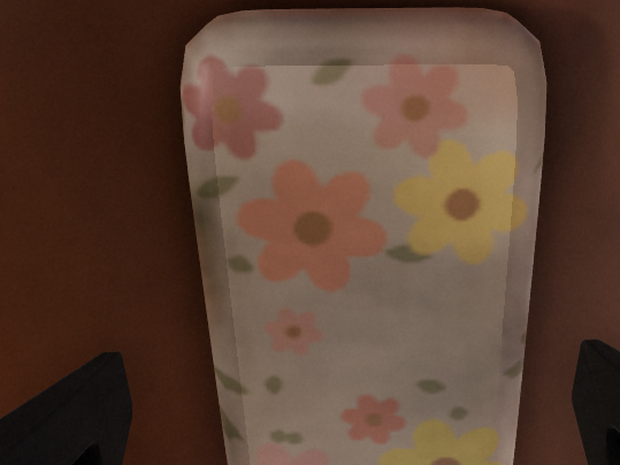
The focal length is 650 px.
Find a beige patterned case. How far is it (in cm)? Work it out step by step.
Position in the image: (311, 184)
Opposite edges: (196, 235), (535, 235)
Size in pixels = 535 - 196 = 339 px
Physical size ~ 5.6 cm
Distance = focal length * physical size / size in pixels = 650 * 5.6 / 339 = 10.7 cm
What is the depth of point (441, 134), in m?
0.099
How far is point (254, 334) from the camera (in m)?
0.113
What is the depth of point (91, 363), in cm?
10.2
